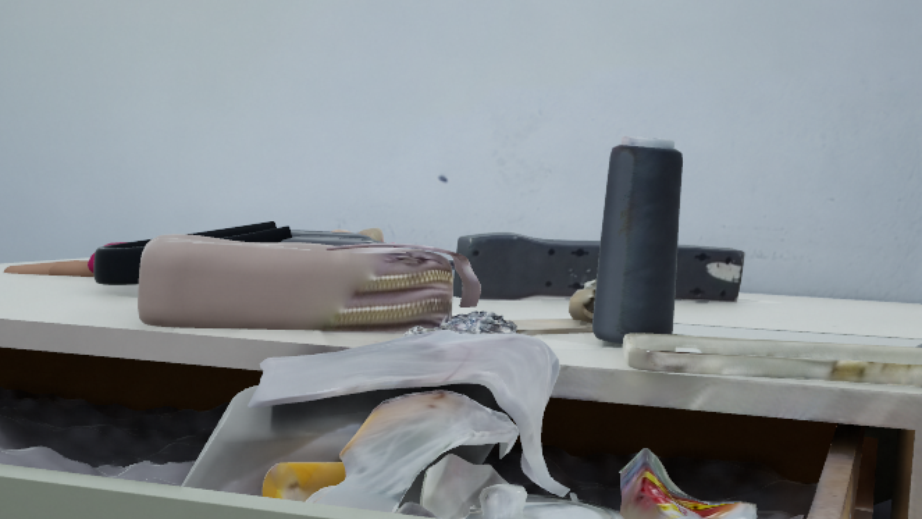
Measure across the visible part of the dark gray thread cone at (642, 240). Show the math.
Actual size ≈ 4.2 cm
Opposite edges: (601, 238), (678, 242)
Apparent size = √((678 − 601)² + (242 − 238)²) = 77 px
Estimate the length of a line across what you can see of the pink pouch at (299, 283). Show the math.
Actual size ≈ 20.6 cm
Opposite edges: (139, 280), (480, 287)
Apparent size = √((480 − 139)² + (287 − 280)²) = 341 px
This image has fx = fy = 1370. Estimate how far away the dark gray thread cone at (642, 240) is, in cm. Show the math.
Depth = focal length × actual size ÷ apparent size = 1370 × 4.2 ÷ 77 = 74.7 cm
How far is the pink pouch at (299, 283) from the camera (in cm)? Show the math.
Depth = focal length × actual size ÷ apparent size = 1370 × 20.6 ÷ 341 = 82.8 cm
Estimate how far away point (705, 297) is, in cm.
109.3
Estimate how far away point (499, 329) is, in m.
0.766
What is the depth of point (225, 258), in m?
0.768
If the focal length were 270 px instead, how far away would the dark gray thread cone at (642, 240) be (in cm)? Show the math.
Depth = focal length × actual size ÷ apparent size = 270 × 4.2 ÷ 77 = 14.7 cm
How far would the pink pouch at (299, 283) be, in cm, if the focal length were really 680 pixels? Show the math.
Depth = focal length × actual size ÷ apparent size = 680 × 20.6 ÷ 341 = 41.1 cm
